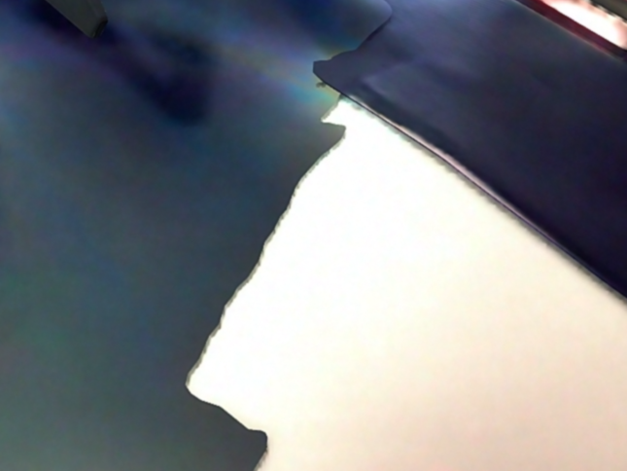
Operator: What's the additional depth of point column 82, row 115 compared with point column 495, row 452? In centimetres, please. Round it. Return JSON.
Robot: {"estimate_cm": 6}
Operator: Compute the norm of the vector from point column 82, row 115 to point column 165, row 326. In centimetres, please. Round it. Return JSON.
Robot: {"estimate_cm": 12}
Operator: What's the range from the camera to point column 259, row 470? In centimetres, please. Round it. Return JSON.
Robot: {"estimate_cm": 17}
